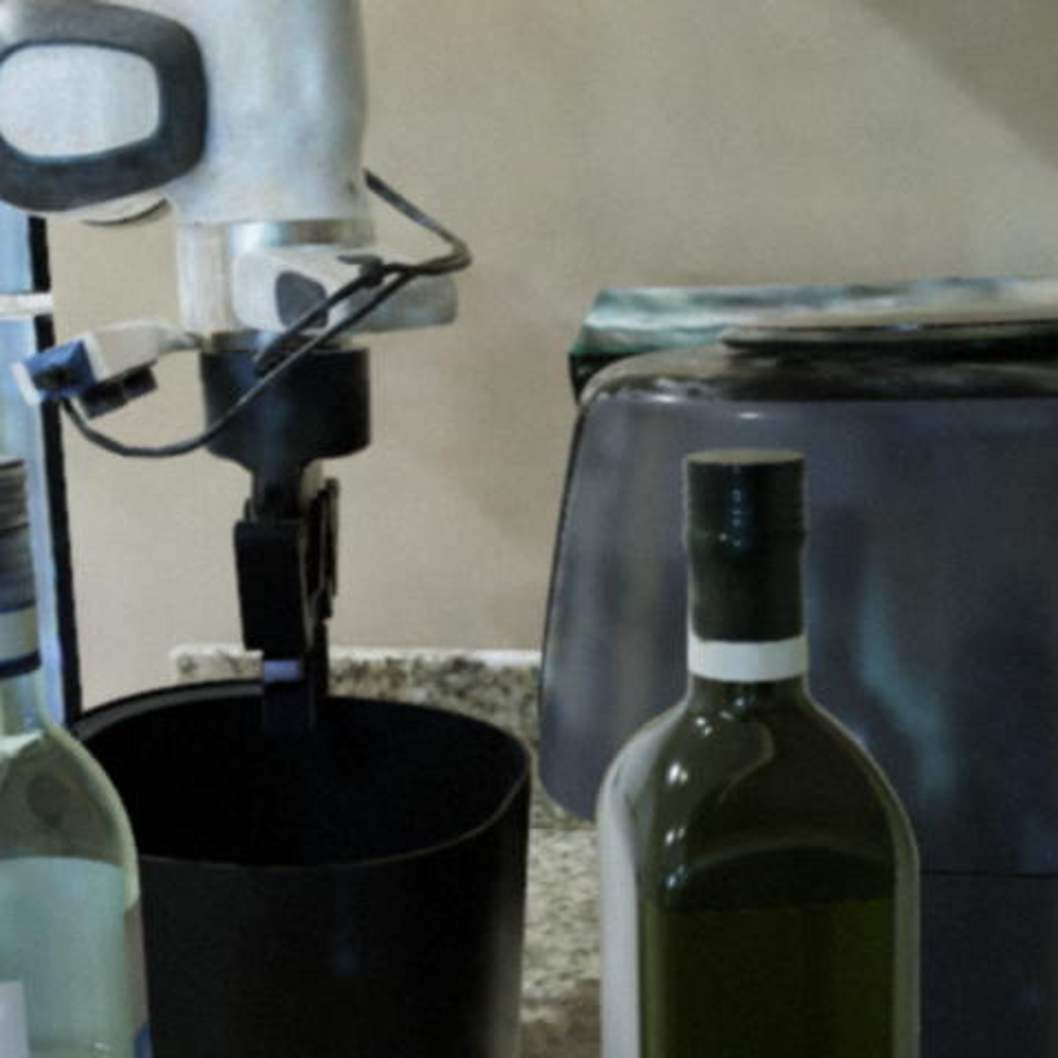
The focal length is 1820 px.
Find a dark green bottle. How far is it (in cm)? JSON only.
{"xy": [739, 805], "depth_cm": 44.5}
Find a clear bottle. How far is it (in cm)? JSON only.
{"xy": [25, 973], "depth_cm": 50.0}
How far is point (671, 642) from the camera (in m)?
0.576
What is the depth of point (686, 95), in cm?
102.9
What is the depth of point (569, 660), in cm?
61.5
